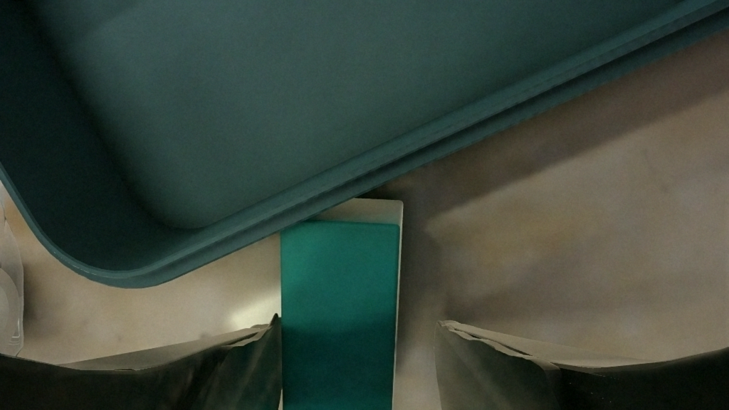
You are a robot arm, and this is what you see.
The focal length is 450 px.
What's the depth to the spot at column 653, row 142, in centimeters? I'd say 10.7 cm.
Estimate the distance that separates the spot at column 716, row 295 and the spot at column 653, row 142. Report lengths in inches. It's about 1.7 in.
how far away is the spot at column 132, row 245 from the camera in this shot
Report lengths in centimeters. I'd say 10.8 cm.
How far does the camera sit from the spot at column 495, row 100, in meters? Roughly 0.084 m from the viewpoint.
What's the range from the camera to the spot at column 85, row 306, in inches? I'd estimate 5.2 in.
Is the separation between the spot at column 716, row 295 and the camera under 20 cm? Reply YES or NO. YES
